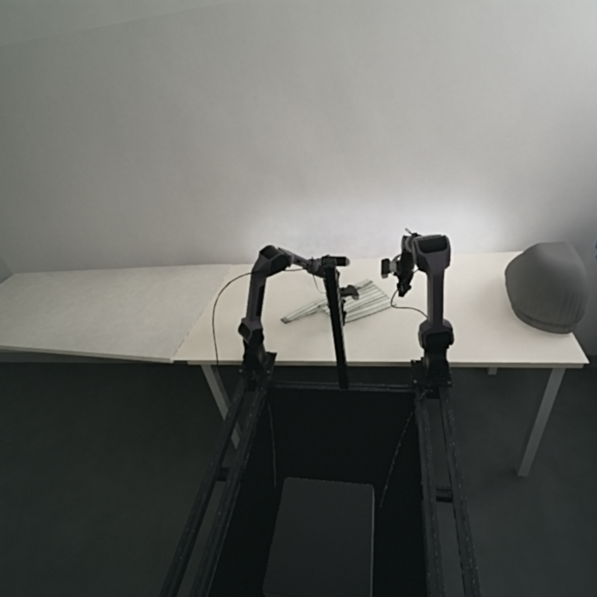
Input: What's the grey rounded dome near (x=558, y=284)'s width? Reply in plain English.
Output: I'd estimate 0.29 meters.
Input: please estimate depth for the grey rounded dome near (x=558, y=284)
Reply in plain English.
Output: Its depth is about 1.30 meters.
